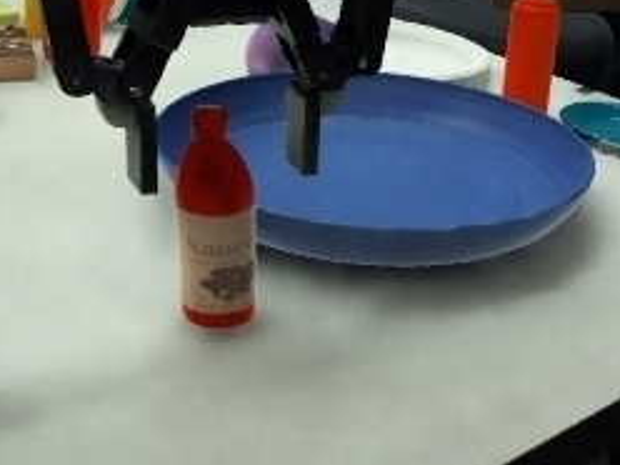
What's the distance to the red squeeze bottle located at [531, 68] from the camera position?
67.6 centimetres or so.
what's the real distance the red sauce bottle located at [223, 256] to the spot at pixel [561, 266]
Around 18.8 centimetres, point to point.
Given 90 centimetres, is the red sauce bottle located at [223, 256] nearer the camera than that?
Yes
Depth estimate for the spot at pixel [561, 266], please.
51.0 centimetres or so.
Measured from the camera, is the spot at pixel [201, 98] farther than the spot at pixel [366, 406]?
Yes
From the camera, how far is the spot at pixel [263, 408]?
About 39.2 centimetres.
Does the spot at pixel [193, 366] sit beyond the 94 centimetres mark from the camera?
No
